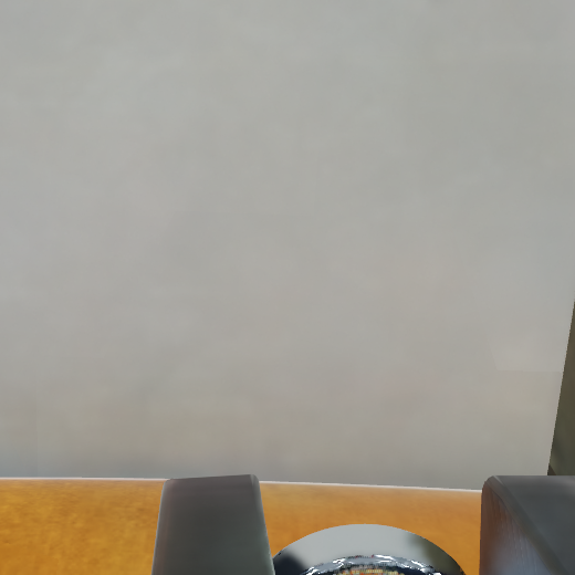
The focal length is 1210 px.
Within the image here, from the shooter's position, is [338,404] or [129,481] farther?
[338,404]

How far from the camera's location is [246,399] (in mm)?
530

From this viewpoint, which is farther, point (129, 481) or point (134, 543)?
point (129, 481)

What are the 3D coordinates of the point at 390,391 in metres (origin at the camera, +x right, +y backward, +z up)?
(0.045, -0.535, -0.046)

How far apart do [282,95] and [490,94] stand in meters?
0.08

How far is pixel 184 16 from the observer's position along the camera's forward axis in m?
0.47

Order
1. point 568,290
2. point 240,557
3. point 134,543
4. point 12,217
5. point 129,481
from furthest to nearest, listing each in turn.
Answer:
1. point 568,290
2. point 12,217
3. point 129,481
4. point 134,543
5. point 240,557

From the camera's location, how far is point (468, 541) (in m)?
0.41

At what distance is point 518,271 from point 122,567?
0.22 m

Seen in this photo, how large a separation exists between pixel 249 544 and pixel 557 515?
0.02 m

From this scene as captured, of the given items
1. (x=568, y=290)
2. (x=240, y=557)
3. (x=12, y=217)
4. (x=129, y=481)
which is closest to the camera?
(x=240, y=557)

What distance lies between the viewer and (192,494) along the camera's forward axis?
0.284ft

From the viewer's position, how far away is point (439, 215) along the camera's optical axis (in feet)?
1.68

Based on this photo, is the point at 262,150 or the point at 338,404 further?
the point at 338,404

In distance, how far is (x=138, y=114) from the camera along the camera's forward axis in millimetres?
486

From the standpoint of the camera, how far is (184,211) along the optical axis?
50.1 cm

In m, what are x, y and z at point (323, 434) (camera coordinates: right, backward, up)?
(0.016, -0.539, -0.065)

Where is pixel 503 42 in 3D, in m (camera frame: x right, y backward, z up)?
(0.085, -0.490, 0.097)

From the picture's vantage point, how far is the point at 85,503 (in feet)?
1.36

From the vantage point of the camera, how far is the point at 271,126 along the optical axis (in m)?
0.49

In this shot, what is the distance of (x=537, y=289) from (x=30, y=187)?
218 mm

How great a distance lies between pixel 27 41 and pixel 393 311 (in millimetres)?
188

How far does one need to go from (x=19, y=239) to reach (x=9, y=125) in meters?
0.05
